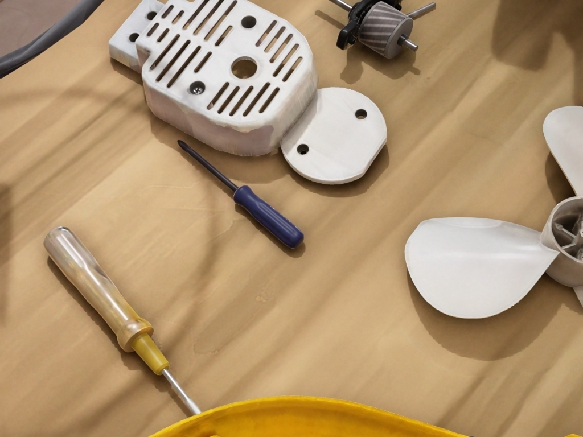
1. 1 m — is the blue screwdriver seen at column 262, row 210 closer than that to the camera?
Yep
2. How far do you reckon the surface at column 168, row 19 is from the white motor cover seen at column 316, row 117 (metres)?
Roughly 0.091 m
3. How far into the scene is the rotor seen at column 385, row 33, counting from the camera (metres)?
Roughly 0.508 m
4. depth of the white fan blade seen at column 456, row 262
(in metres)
Roughly 0.449 m
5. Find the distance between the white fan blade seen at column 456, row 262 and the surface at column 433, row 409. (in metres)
Roughly 0.070 m
